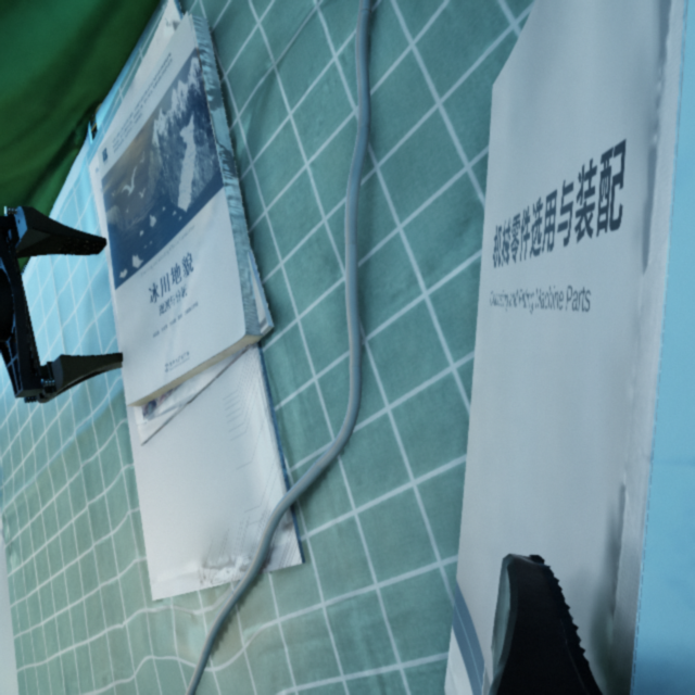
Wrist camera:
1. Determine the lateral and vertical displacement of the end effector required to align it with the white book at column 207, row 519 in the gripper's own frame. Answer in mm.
left: 164, then down: 168
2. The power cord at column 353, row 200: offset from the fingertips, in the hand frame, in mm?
left: 59, then up: 56, then forward: 243
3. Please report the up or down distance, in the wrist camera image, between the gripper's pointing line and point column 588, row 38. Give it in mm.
up: 99
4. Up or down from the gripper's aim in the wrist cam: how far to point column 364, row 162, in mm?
up: 74
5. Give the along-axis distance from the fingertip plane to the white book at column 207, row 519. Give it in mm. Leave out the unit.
311
